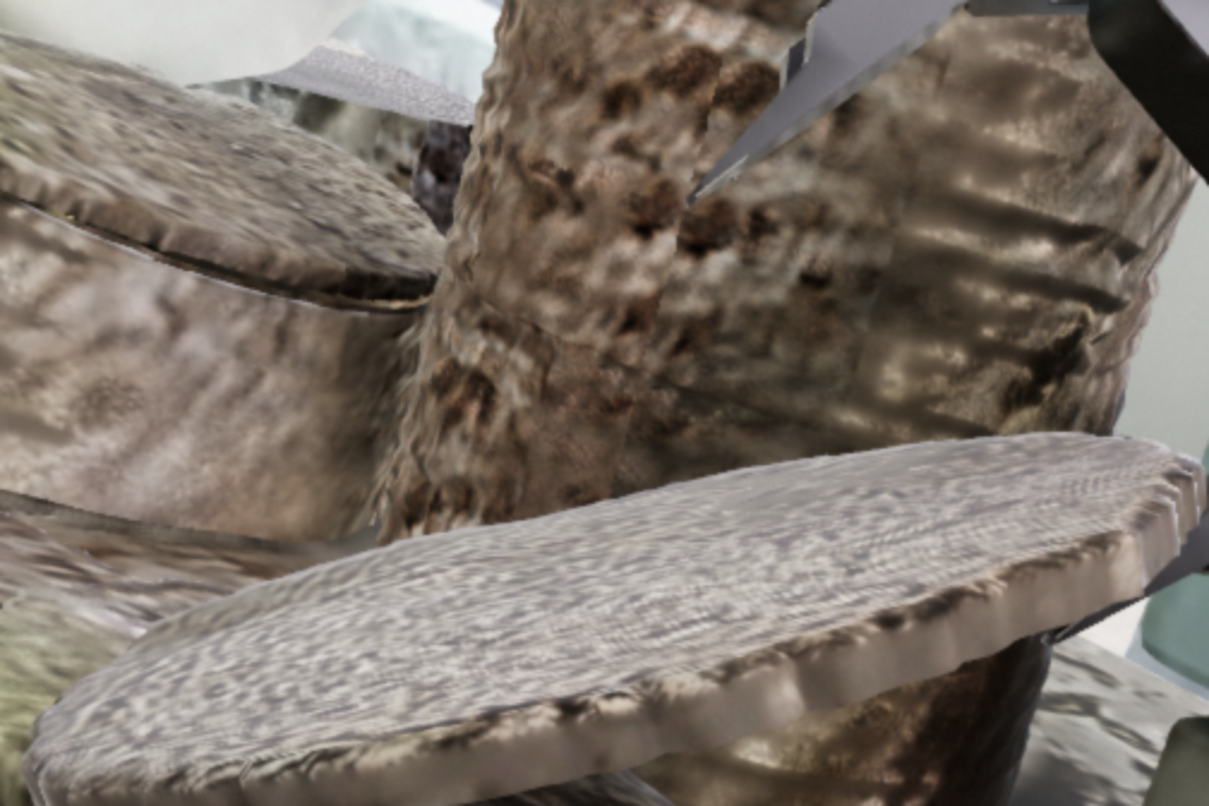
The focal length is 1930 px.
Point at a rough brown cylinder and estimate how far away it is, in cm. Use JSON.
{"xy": [512, 202], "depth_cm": 51.1}
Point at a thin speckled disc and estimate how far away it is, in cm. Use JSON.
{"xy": [989, 519], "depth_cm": 29.9}
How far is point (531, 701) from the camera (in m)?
0.248
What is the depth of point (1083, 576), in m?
0.262
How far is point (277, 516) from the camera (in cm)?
61.4
